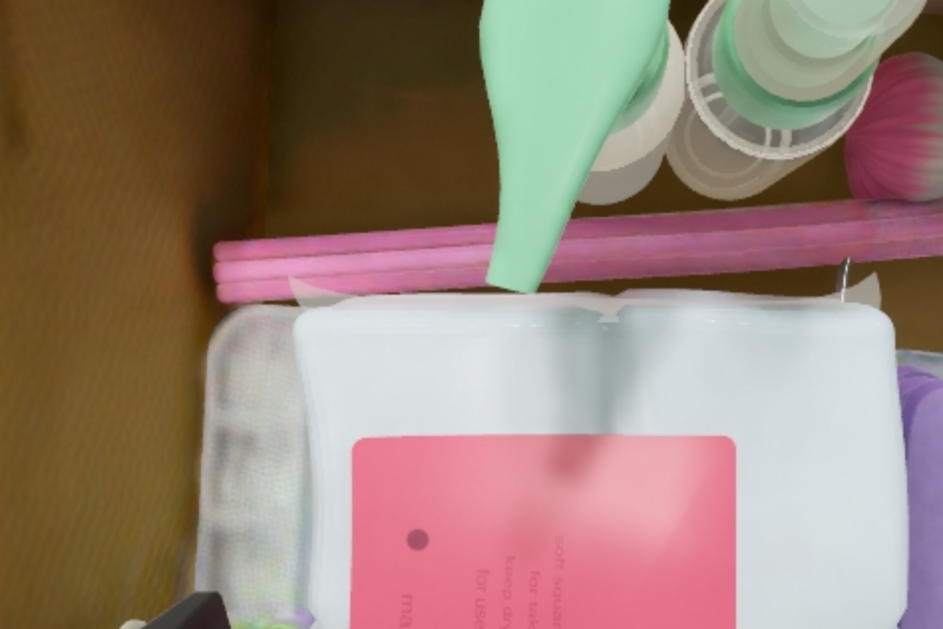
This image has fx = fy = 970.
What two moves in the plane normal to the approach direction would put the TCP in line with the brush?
6.2 cm to the right, then 2.8 cm up
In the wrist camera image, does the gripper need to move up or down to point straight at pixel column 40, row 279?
up
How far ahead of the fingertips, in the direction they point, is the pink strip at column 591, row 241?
9.1 cm
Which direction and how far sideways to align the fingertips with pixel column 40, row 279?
8.2 cm to the left
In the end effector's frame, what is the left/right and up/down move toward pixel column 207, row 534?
7.9 cm to the left, then 4.4 cm down
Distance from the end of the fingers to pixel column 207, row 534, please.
11.1 cm
